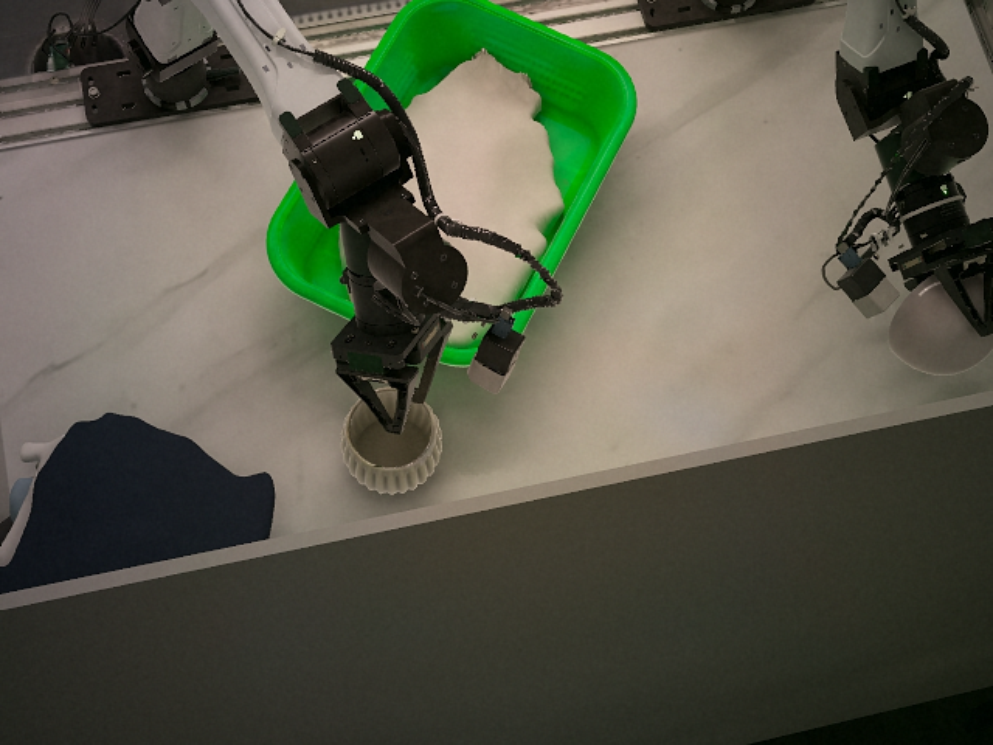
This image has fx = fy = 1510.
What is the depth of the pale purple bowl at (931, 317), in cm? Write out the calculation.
True size ≈ 9.3 cm
Edges: (903, 302), (968, 369)
Size in the image = √((968 - 903)² + (369 - 302)²) = 93 px
Depth = focal length · true size / size in the image = 1510 · 9.3 / 93 = 151.0 cm
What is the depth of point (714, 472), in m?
0.50
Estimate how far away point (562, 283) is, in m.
1.54
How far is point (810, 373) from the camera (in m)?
1.51
